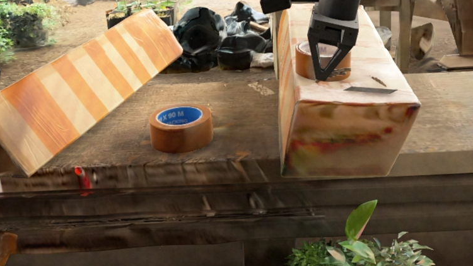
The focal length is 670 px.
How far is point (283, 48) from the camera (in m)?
1.353
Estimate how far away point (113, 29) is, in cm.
137.7
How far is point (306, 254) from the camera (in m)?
0.992
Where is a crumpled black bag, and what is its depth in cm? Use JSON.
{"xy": [204, 43], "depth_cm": 234.5}
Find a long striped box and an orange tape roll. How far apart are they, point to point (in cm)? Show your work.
Long striped box: pixel (120, 69), depth ≈ 132.1 cm
Orange tape roll: pixel (192, 128), depth ≈ 108.8 cm
Difference across the image ≈ 18.9 cm
Depth difference = 132.1 - 108.8 = 23.3 cm
Total distance = sqrt(difference across the image^2 + depth difference^2) = sqrt(18.9^2 + 23.3^2) = 30.0 cm
